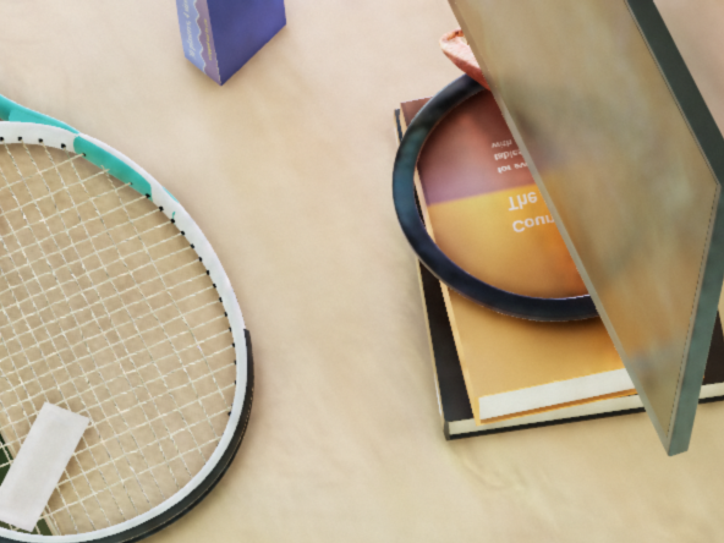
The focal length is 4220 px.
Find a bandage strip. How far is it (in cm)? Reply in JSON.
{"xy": [49, 465], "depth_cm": 294.2}
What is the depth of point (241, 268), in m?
3.02
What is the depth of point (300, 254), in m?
3.02
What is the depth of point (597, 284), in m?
2.79
